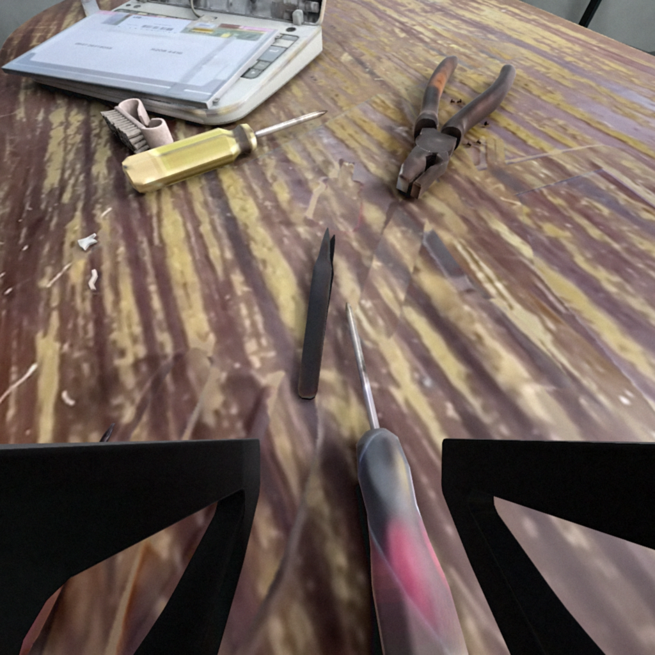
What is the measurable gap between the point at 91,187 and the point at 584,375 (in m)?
0.33

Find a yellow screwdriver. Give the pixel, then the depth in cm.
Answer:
(160, 165), 20.7 cm

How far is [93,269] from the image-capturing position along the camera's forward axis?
0.596 ft

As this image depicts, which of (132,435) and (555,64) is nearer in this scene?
(132,435)

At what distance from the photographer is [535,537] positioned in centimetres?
11.1

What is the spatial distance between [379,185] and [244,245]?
0.11m

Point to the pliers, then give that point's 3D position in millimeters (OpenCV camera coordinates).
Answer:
(437, 149), at (79, -128, 218)

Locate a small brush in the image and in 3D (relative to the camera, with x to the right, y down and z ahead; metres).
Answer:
[133, 134], at (-0.149, -0.148, 0.231)

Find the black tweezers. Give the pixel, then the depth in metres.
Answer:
[315,315], 0.157 metres

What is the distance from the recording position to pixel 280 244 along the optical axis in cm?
19.0

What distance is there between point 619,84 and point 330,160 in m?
0.31

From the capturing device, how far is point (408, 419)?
5.26 inches

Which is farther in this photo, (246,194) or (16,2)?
(16,2)

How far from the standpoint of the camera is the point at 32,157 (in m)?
0.24

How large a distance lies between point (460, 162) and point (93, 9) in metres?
0.59

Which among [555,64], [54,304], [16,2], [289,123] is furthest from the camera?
[16,2]

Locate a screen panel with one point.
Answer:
(180, 61)

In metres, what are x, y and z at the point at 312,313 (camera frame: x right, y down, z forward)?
(-0.008, -0.007, 0.157)

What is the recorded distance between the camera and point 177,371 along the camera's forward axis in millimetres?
147

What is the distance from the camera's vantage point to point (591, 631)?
9.8 cm

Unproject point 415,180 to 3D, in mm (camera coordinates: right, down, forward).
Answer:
(61, -102, 209)

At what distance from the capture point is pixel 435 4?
43.0cm
